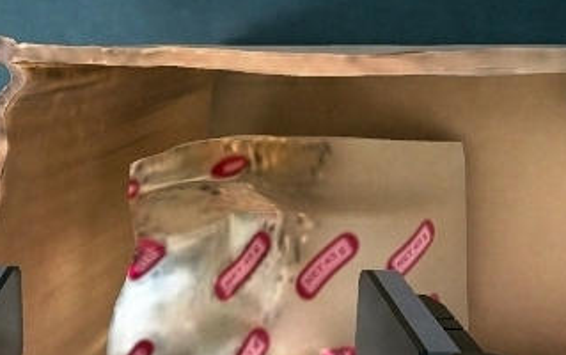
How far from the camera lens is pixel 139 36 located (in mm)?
310

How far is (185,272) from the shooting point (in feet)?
0.658

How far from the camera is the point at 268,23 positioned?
29.6 cm

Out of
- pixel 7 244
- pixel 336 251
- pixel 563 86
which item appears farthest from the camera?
pixel 563 86

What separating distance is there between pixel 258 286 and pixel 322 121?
0.313ft

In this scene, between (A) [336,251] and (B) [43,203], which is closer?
(B) [43,203]

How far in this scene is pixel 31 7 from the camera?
1.047 feet

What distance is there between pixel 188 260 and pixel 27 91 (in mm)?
67

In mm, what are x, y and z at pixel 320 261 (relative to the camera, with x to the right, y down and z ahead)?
(11, 26, 235)

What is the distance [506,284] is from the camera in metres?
0.293

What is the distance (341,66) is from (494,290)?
0.186m

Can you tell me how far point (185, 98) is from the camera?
271mm

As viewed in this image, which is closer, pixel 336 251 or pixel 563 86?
pixel 336 251

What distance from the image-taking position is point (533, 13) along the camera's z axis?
0.897ft

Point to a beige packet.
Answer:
[213, 256]

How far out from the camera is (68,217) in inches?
7.93

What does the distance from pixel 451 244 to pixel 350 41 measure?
85 mm

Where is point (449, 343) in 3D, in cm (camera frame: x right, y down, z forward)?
(2.6, 2.6, 12.2)
